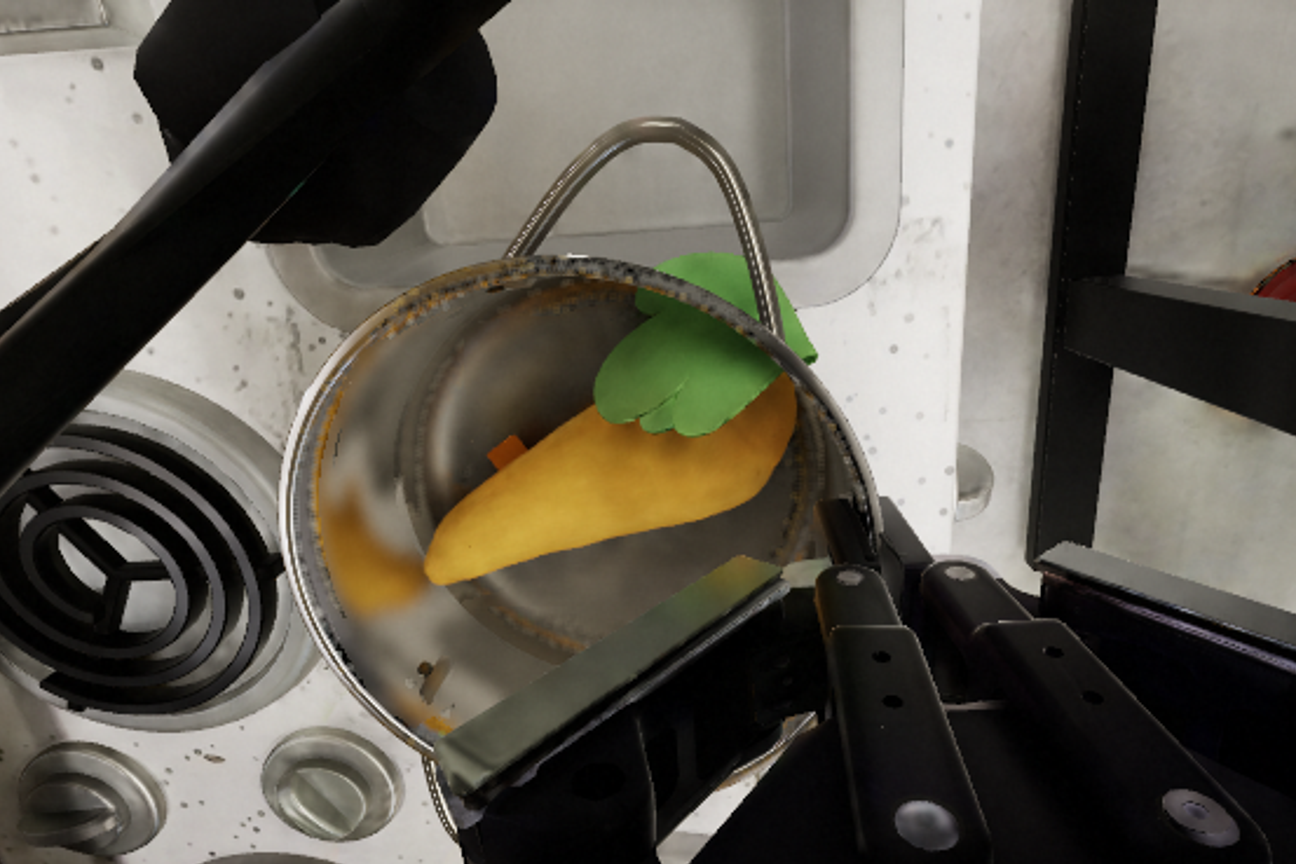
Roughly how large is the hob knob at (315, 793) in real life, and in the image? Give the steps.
Physical span: about 3.4 cm
Endpoints: (281, 776), (362, 817)
Span in pixels = sqrt((362 - 281)^2 + (817 - 776)^2) = 91 px
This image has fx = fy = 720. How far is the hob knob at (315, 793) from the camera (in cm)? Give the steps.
Depth = focal length * physical span / span in pixels = 720 * 3.4 / 91 = 26.9 cm
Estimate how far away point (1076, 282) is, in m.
0.719
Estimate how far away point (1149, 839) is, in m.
0.066
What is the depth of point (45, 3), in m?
0.179
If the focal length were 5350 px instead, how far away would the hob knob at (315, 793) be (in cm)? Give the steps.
Depth = focal length * physical span / span in pixels = 5350 * 3.4 / 91 = 199.9 cm
